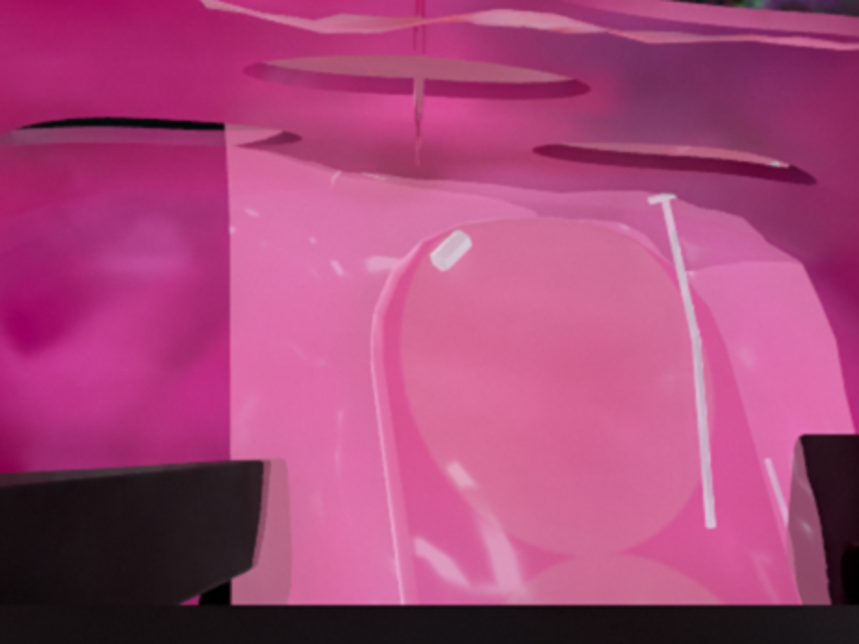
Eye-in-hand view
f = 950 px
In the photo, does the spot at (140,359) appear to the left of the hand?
Yes.
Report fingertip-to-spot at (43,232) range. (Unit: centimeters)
6.7
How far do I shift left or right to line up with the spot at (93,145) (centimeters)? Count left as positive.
4.8
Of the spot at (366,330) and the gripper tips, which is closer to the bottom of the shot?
The gripper tips.
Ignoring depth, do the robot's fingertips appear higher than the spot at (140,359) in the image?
No.
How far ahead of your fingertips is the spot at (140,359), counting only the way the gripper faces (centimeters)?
1.4
